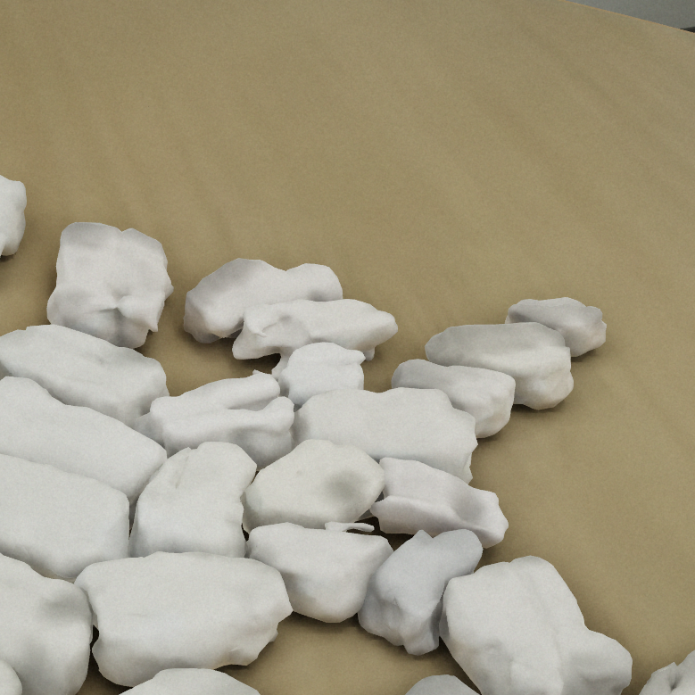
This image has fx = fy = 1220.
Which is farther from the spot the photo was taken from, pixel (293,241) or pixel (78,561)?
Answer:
Pixel (293,241) is more distant.
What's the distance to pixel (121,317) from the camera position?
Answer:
Roughly 19.7 cm from the viewpoint.
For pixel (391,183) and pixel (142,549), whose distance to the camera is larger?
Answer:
Pixel (391,183).
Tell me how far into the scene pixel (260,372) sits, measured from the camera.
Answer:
Approximately 19.7 cm.
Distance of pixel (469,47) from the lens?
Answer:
Roughly 35.4 cm from the viewpoint.
